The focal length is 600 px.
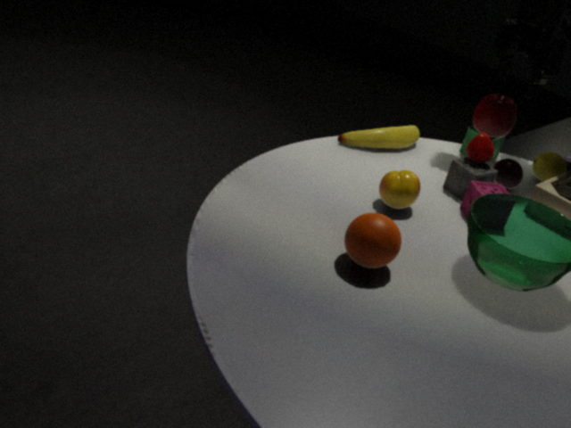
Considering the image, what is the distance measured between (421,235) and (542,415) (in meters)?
0.321

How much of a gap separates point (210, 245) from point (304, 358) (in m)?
0.212

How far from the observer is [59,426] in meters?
1.722

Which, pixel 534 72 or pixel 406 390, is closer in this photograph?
pixel 406 390

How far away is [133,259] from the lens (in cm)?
243.0

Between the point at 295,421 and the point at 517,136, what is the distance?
1.182 meters

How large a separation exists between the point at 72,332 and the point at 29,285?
29.6cm

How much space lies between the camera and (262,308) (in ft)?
2.229

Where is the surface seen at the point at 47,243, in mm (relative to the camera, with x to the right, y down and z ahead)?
(-953, 120, 2416)

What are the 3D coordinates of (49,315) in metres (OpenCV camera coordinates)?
(-0.817, 0.350, 2.086)

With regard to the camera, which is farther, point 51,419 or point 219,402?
point 219,402

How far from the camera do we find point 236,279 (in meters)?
0.716

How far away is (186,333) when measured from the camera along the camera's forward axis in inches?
83.66

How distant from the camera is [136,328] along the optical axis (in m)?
2.104

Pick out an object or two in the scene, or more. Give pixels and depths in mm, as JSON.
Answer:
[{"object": "yellow fruit", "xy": [402, 184], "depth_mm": 896}, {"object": "green bowl", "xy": [527, 232], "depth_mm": 858}, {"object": "red apple", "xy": [499, 106], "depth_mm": 1080}, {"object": "orange", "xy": [372, 232], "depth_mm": 742}, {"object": "yellow banana", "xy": [407, 136], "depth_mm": 1119}]

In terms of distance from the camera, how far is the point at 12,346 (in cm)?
194.0

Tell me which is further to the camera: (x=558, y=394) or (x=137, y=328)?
(x=137, y=328)

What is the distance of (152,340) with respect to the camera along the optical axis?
207.0 cm
